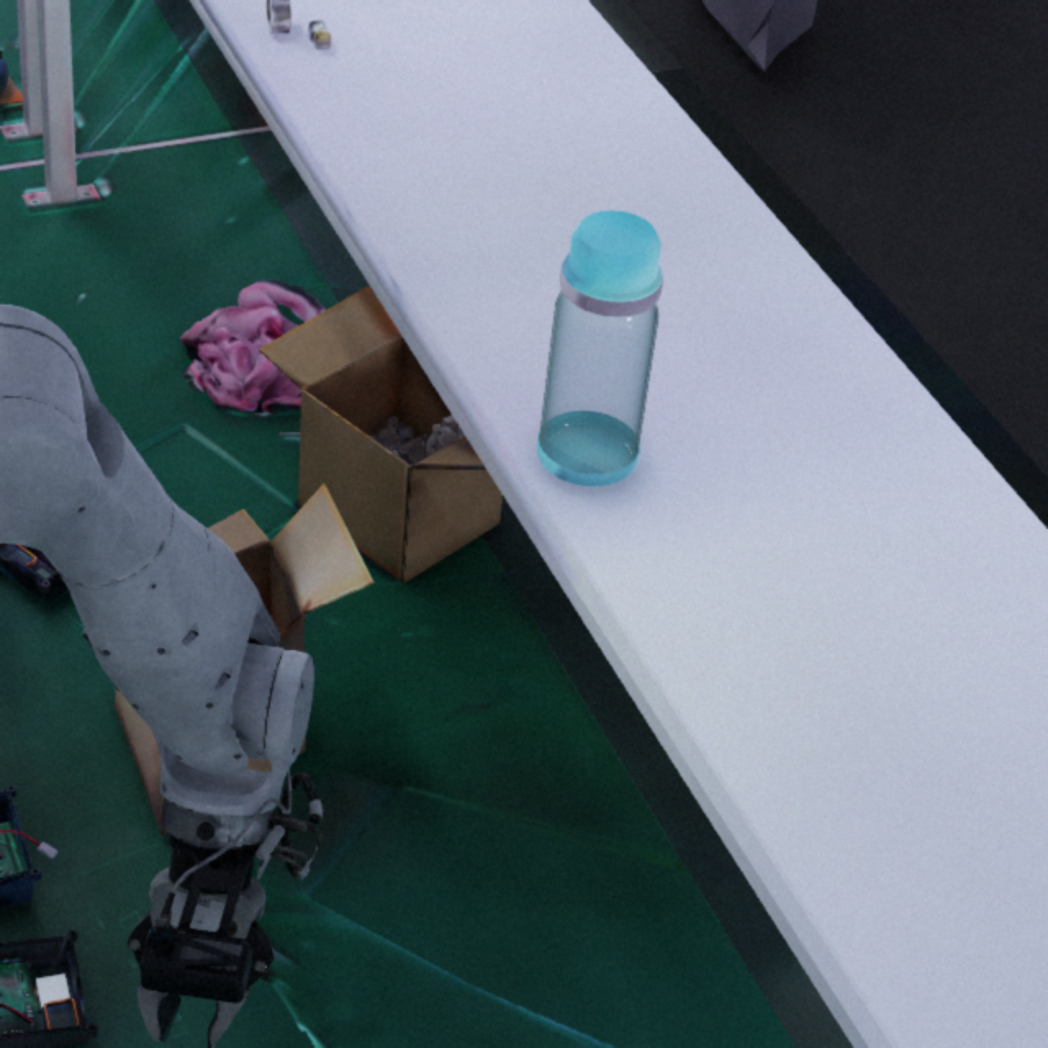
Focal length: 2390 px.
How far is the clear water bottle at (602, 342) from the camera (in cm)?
164.8
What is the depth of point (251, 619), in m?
1.562
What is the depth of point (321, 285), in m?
2.579
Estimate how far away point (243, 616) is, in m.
1.549
